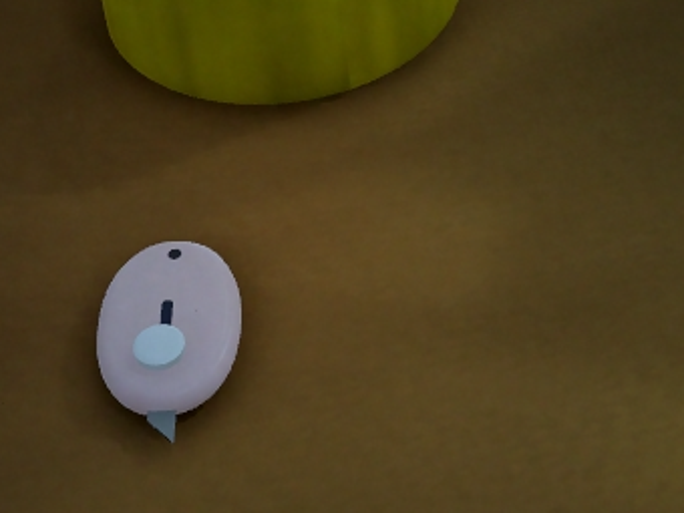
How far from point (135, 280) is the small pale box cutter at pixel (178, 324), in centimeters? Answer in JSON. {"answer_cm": 2.1}
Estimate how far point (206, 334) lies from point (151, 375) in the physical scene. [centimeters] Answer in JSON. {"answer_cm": 1.8}
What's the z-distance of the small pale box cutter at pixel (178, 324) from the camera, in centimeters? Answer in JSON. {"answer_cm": 49.1}
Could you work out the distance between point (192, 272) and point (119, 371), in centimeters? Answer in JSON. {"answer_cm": 3.6}
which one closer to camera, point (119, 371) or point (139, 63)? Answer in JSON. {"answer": "point (119, 371)"}
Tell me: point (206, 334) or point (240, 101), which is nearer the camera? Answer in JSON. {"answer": "point (206, 334)"}
